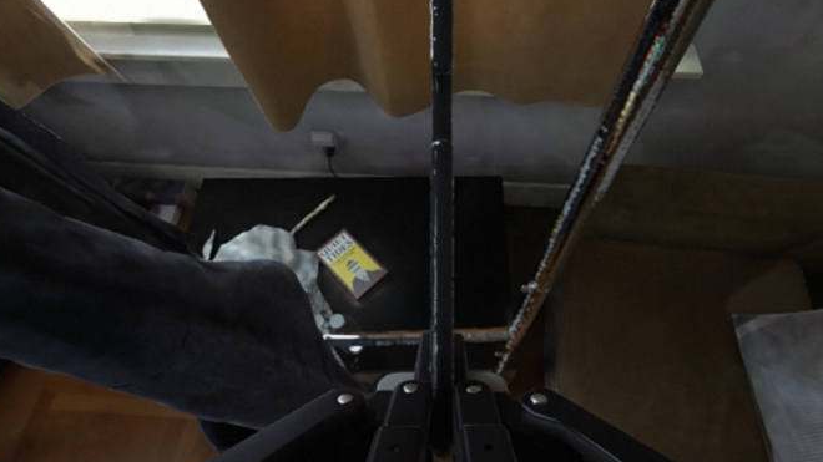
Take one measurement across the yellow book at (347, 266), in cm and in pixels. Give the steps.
Actual size ≈ 10.3 cm
Endpoints: (336, 277), (365, 250)
Apparent size = √((365 - 336)² + (277 - 250)²) = 40 px
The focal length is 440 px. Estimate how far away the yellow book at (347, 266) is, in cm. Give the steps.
Depth = focal length · actual size / apparent size = 440 · 10.3 / 40 = 113.3 cm
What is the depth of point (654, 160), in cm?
149.5
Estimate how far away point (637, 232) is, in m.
1.200
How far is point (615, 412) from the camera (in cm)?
99.0
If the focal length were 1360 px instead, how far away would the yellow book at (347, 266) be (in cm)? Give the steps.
Depth = focal length · actual size / apparent size = 1360 · 10.3 / 40 = 350.2 cm
